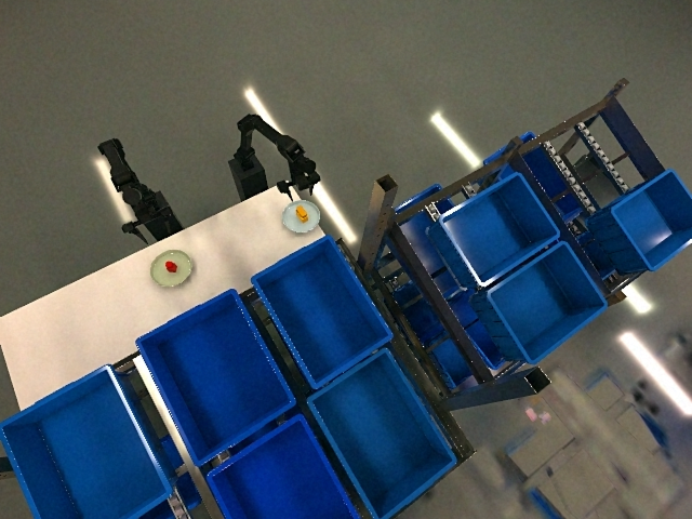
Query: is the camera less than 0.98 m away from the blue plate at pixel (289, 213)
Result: nope
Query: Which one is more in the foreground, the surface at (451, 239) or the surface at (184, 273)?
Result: the surface at (451, 239)
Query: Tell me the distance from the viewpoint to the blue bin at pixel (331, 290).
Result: 1.68 m
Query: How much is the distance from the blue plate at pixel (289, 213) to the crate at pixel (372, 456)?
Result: 1.14 m
